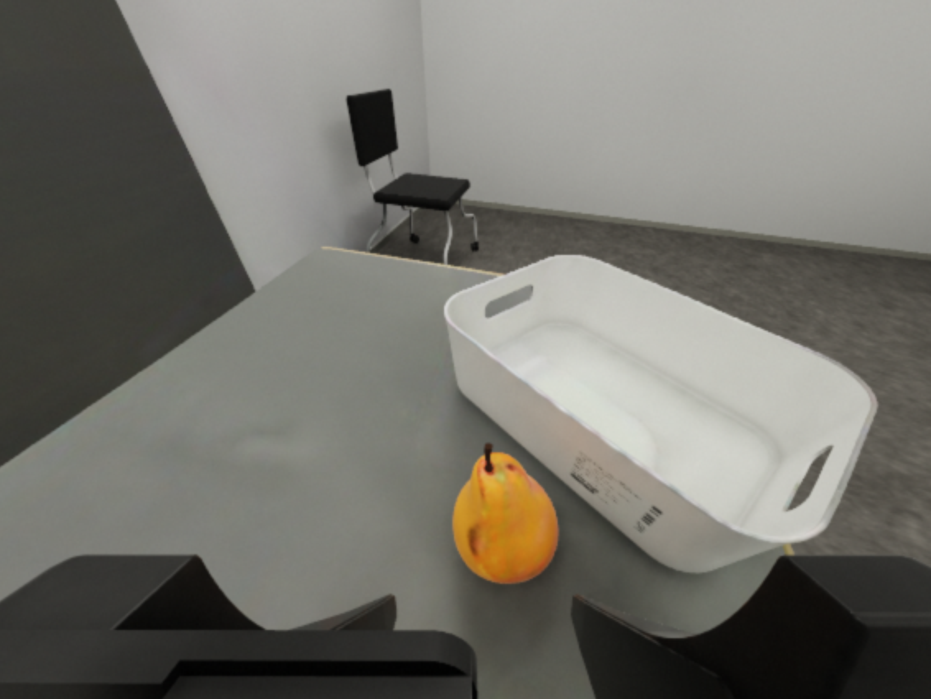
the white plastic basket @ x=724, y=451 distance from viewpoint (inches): 12.1
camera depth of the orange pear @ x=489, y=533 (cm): 19.3
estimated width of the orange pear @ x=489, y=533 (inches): 2.7
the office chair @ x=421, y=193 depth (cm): 176.3
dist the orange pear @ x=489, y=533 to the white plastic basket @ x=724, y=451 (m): 0.250
